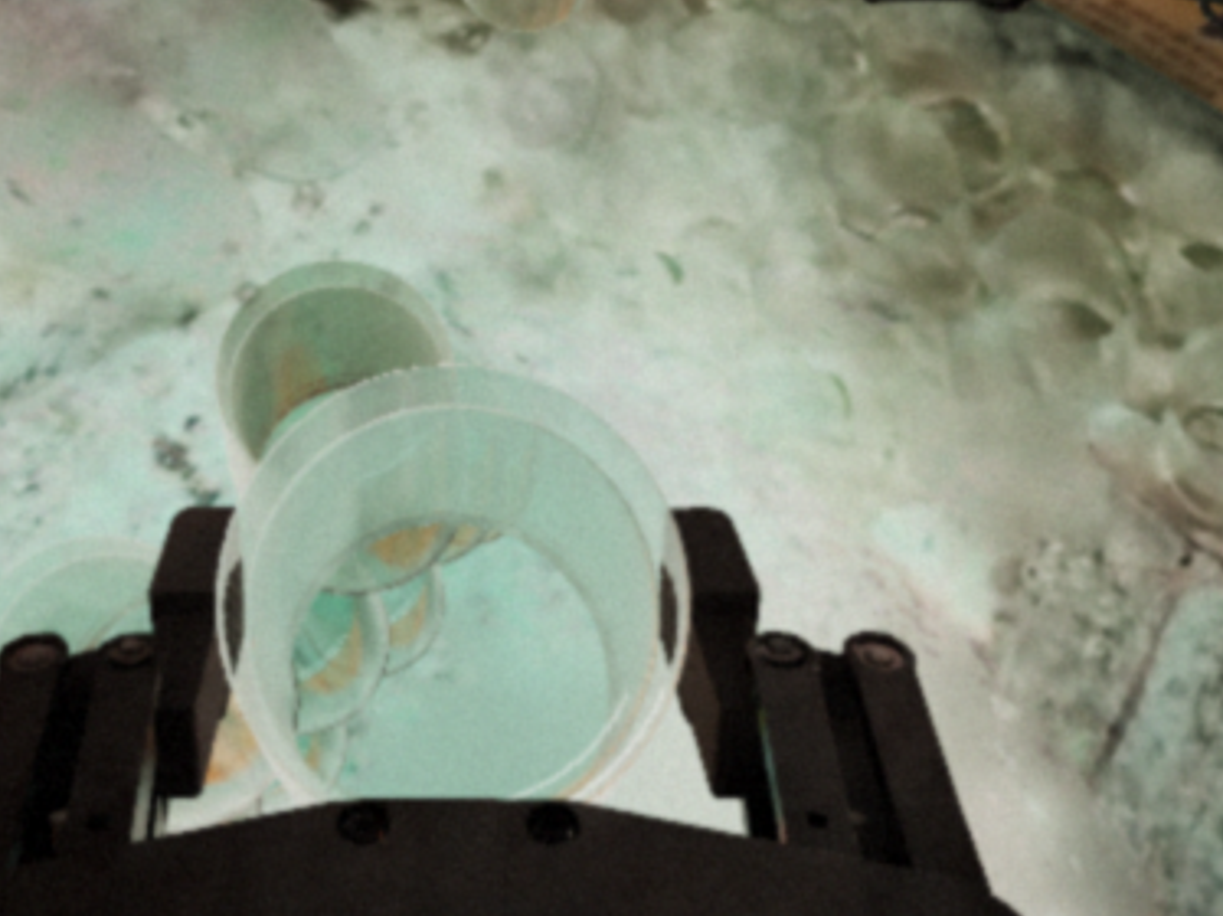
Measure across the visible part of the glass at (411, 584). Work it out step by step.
Actual size ≈ 5.1 cm
Endpoints: (216, 587), (689, 582)
Size in the image = sqrt((689 - 216)^2 + (587 - 582)^2) = 473 px
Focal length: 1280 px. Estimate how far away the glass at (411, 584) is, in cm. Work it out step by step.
Distance = focal length * actual size / size in the image = 1280 * 5.1 / 473 = 13.8 cm
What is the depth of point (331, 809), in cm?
11.1
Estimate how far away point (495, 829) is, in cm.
10.9
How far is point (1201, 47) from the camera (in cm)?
65.7
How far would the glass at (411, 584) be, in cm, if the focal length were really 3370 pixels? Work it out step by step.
Distance = focal length * actual size / size in the image = 3370 * 5.1 / 473 = 36.3 cm
